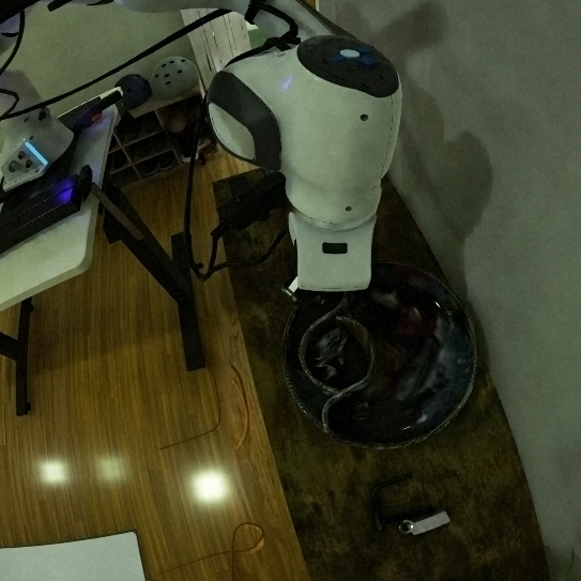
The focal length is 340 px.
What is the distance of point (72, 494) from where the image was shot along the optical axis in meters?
1.07

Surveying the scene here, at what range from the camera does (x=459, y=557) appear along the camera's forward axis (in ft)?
1.08

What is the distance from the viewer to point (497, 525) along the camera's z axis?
0.34 meters

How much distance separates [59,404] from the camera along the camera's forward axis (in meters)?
1.27

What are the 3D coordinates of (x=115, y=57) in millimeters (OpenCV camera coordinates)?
(-997, -1337, 1429)

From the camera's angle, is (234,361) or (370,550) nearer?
(370,550)

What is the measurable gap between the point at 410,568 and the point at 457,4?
28.00 inches

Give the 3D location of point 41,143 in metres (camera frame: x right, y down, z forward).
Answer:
(-0.543, -0.326, 0.552)

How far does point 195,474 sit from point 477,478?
104.0cm

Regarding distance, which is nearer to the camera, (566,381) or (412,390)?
(566,381)

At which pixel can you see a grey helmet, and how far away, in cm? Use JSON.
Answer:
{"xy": [173, 71], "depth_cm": 133.4}

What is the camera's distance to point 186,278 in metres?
1.40

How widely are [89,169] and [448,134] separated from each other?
62.3 centimetres

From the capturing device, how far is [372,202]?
0.27m

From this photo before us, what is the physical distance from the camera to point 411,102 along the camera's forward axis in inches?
17.74

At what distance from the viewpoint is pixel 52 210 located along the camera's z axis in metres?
0.54

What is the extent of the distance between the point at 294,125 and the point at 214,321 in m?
1.23

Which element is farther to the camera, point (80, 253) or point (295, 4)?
point (80, 253)

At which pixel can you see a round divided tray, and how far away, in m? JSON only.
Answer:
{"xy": [399, 346], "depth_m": 0.478}
